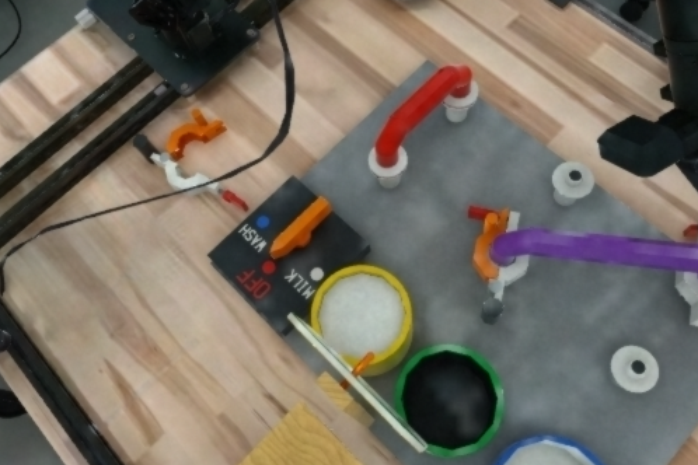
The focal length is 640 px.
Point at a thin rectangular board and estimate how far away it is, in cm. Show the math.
Position in the image: (356, 383)
Endpoints: (288, 313), (424, 449)
Apparent size = sqrt((424 - 288)**2 + (449 - 313)**2) = 192 px
Actual size ~ 12.8 cm
Distance from the camera = focal length * actual size / apparent size = 640 * 12.8 / 192 = 42.7 cm
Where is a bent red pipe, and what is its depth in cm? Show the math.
Position in the image: (388, 160)
Endpoints: (371, 168), (470, 70)
Apparent size = sqrt((470 - 371)**2 + (168 - 70)**2) = 139 px
Actual size ~ 13.9 cm
Distance from the camera = focal length * actual size / apparent size = 640 * 13.9 / 139 = 64.0 cm
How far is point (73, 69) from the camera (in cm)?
81.7
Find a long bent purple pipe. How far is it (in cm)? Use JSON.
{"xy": [663, 257], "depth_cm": 53.1}
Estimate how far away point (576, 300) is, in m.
0.627
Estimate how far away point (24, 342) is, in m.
0.660
